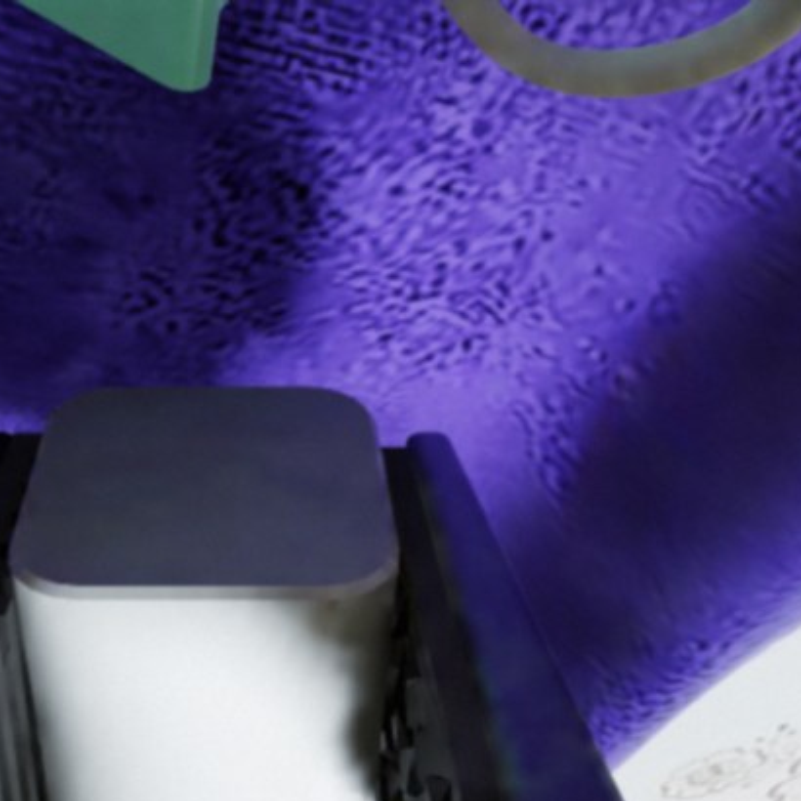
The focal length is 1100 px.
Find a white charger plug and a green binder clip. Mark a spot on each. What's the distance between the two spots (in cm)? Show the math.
White charger plug: at (202, 626), depth ~ 6.7 cm
Green binder clip: at (725, 49), depth ~ 4.1 cm
Offset in the image plane ~ 3.3 cm
Depth offset = 6.7 - 4.1 = 2.6 cm
Distance = sqrt(offset in the image plane**2 + depth offset**2) = sqrt(3.3**2 + 2.6**2) = 4.2 cm
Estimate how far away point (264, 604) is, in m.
0.07
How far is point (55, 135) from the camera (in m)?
0.09
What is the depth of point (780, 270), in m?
0.10
